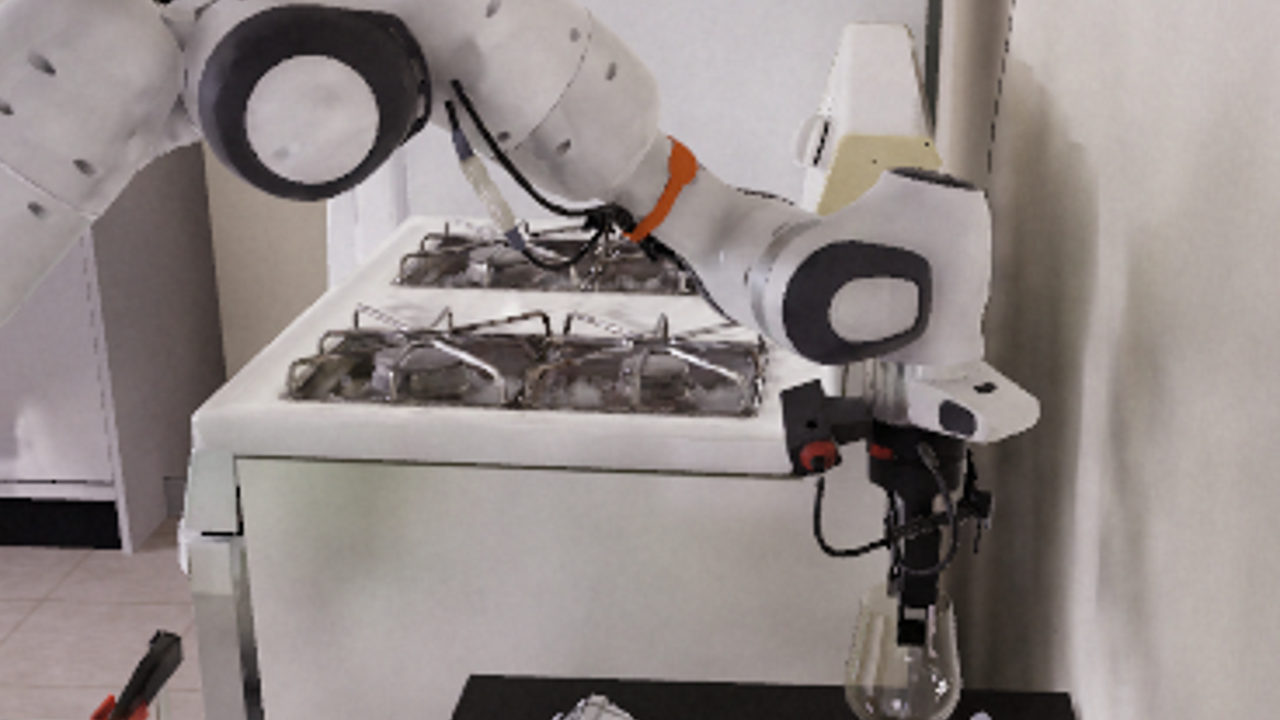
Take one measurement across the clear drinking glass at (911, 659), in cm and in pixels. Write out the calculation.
Actual size ≈ 8.2 cm
Opposite edges: (848, 659), (956, 659)
Apparent size = 956 − 848 = 108 px
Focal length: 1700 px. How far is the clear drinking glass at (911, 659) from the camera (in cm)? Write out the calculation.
Distance = focal length × actual size / apparent size = 1700 × 8.2 / 108 = 129.1 cm
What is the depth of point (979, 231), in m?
1.182
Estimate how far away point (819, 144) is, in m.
1.656
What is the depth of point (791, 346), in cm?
115.0
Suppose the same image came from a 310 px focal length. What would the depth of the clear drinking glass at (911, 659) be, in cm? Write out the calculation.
Distance = focal length × actual size / apparent size = 310 × 8.2 / 108 = 23.5 cm
